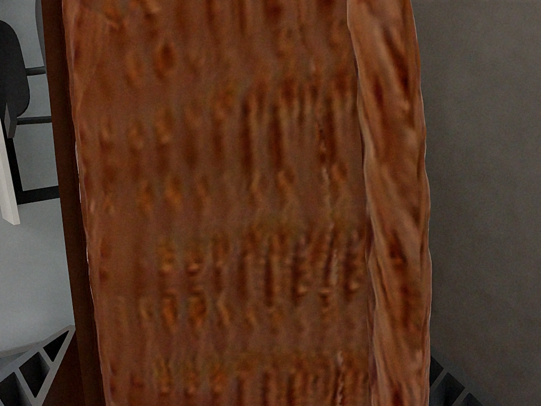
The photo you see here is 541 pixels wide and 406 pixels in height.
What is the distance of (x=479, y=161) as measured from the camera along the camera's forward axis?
0.18m

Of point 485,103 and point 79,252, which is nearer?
point 79,252

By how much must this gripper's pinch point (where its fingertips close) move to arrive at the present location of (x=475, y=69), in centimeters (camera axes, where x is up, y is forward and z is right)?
(8.2, 0.2, 6.7)

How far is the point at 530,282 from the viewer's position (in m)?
0.17

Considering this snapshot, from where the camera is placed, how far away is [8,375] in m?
0.15

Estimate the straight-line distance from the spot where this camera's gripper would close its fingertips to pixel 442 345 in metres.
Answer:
0.08

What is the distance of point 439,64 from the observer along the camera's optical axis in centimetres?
18.6

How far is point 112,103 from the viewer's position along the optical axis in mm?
118

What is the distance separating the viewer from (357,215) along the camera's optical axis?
0.383 ft

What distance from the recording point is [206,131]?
0.12 m

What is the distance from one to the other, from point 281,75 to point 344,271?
1.54 inches

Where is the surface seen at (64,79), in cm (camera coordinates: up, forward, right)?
(2.5, 12.6, -4.2)

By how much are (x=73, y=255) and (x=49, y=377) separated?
0.04 metres

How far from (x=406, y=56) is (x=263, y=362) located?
0.06 m

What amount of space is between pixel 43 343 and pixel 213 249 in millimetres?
68

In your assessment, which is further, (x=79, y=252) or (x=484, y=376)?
(x=484, y=376)

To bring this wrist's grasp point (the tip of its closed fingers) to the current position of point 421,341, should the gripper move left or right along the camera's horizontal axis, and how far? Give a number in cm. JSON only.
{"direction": "right", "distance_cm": 3.7}

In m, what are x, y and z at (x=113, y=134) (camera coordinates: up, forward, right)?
(0.013, 0.119, -0.030)

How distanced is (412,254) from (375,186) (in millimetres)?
14

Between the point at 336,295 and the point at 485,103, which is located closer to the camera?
the point at 336,295

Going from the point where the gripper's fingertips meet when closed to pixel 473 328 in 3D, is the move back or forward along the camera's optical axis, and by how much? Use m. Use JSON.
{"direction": "forward", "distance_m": 0.021}

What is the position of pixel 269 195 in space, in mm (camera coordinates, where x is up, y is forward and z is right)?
(1, 117, 0)

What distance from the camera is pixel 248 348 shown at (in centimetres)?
12.3

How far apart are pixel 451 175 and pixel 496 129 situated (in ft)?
0.08

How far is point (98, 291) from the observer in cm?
12.5
